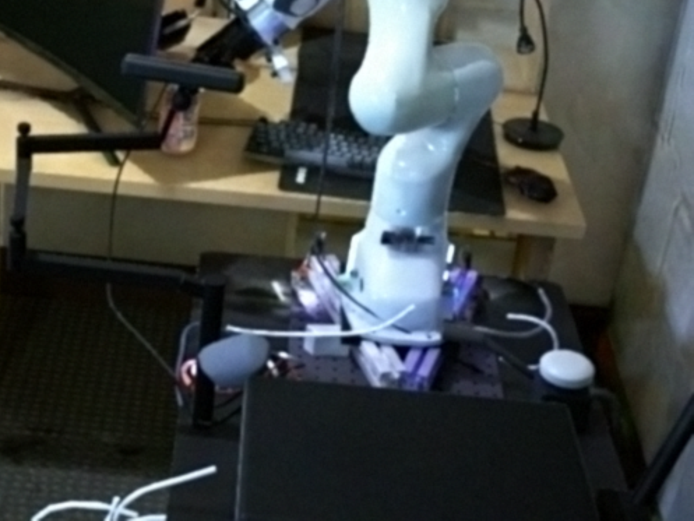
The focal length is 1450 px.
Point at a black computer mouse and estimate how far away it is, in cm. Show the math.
Position in the image: (538, 187)
Edge pixels: (502, 171), (556, 195)
Size in pixels = √((556 − 502)² + (195 − 171)²) = 59 px
Real size ≈ 11.0 cm
Distance from the camera = focal length × real size ÷ size in pixels = 1450 × 11.0 ÷ 59 = 270.3 cm
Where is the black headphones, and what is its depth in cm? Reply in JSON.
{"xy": [172, 21], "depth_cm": 278.6}
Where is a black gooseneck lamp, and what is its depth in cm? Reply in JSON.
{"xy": [542, 134], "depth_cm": 283.1}
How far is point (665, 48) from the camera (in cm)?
329.7
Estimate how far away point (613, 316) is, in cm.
353.5
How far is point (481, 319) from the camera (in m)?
2.258
